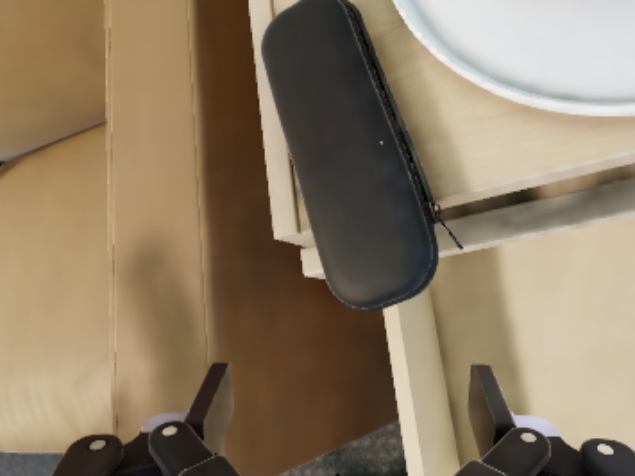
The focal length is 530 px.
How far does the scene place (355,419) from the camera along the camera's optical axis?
55.0 cm

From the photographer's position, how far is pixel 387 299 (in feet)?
0.833

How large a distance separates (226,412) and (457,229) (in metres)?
0.180

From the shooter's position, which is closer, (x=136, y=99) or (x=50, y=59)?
(x=136, y=99)

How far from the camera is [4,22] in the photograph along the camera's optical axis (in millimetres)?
651

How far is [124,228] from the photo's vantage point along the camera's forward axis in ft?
1.425

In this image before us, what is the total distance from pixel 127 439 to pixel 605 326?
0.369 metres

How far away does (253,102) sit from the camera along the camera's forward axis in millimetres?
494

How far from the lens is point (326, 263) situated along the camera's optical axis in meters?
0.266

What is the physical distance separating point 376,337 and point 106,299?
39.7 centimetres

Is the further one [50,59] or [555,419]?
[50,59]

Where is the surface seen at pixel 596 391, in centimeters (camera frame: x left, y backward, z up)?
(-21.1, -38.7, -11.6)

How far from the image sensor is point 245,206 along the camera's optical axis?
17.61 inches

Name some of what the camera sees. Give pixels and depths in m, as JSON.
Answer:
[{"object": "black eyeglass case", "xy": [347, 156], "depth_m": 0.265}]

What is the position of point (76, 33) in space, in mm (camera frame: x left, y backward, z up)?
(300, -671, 255)

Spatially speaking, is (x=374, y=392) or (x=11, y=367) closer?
(x=374, y=392)

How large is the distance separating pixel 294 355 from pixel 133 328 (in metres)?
0.137

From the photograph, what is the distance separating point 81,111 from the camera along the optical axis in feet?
2.753
